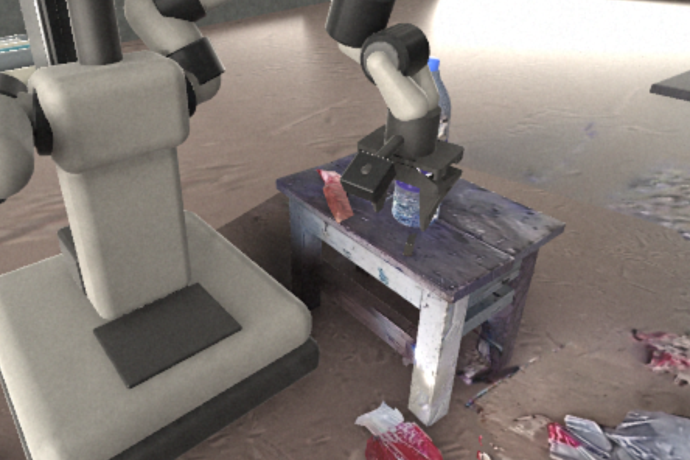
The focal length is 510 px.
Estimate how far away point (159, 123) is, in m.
0.725
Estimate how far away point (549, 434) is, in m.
0.859
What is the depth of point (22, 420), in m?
0.727
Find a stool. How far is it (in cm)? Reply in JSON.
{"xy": [499, 250], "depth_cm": 81.3}
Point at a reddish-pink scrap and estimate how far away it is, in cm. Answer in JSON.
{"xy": [331, 193], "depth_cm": 93.6}
